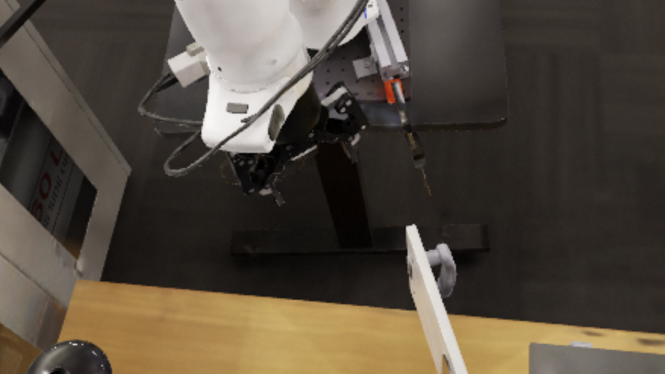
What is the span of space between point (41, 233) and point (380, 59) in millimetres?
904

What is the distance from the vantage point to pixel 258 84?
67.8 centimetres

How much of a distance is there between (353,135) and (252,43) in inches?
8.80

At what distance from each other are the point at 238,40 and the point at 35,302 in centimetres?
128.5

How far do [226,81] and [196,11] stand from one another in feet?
0.283

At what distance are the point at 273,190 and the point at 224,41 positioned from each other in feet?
0.789

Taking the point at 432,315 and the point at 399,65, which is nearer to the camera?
the point at 432,315

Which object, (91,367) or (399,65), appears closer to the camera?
(91,367)

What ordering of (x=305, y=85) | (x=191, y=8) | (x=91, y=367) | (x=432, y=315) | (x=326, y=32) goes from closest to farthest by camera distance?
(x=191, y=8)
(x=432, y=315)
(x=305, y=85)
(x=91, y=367)
(x=326, y=32)

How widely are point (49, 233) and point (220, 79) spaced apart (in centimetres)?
121.9

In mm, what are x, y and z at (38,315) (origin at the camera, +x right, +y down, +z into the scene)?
(-648, 283, 1735)

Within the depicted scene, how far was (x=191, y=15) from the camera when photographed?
2.026ft

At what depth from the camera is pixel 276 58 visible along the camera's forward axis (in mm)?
665

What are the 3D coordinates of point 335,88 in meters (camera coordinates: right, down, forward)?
(0.003, -0.100, 0.799)

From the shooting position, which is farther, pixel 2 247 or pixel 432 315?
pixel 2 247

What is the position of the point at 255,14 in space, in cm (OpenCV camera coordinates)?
(-6.1, -13.7, 61.8)

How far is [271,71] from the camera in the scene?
26.35 inches

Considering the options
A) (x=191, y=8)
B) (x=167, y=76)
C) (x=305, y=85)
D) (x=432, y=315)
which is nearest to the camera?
(x=191, y=8)

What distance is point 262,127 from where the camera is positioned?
674mm

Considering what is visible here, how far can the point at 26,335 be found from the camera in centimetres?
169.0

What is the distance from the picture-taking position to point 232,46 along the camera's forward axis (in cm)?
63.6

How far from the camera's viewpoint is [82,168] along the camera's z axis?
74.96 inches

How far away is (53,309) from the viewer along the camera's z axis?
180.0 cm
